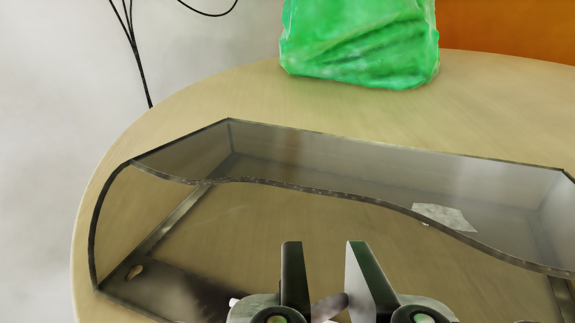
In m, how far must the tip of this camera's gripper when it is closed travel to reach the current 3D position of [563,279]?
0.233

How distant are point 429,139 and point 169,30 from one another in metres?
0.663

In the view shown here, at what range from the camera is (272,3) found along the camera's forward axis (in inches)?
40.67

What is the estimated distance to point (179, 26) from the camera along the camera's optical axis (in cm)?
76.9

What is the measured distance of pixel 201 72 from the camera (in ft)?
2.849

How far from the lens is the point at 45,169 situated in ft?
2.015

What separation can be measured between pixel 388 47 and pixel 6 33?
2.135 feet

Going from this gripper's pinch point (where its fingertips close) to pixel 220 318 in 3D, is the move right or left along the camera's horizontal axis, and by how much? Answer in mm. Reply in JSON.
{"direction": "left", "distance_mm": 59}

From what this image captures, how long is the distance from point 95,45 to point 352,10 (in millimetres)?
524

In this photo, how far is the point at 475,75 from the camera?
60.3 cm

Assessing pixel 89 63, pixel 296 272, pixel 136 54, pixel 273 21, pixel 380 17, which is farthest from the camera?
pixel 273 21

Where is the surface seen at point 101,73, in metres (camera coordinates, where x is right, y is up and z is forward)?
(-0.399, 0.188, 0.649)

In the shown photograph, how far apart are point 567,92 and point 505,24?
42.7cm

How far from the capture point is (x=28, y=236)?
24.59 inches

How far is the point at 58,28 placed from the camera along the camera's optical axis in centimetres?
56.5

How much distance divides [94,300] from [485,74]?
0.719 meters

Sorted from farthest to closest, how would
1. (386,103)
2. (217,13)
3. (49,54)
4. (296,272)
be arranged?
(217,13) → (49,54) → (386,103) → (296,272)

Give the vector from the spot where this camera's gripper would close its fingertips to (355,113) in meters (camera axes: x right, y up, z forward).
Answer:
(0.096, 0.112, 0.374)

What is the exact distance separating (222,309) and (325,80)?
493mm

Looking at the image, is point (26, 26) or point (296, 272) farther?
point (26, 26)

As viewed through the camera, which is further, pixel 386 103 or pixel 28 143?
pixel 28 143

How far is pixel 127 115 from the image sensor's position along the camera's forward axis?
0.725 m

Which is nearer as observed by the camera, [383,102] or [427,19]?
[383,102]

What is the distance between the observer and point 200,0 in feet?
2.611

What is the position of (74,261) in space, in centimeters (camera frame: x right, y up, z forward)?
(-18.3, -8.5, 25.9)

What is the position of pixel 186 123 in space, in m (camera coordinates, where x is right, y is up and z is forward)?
(-0.158, 0.060, 0.472)

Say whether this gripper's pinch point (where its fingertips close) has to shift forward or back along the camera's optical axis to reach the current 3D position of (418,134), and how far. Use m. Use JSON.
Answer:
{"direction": "forward", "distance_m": 0.312}
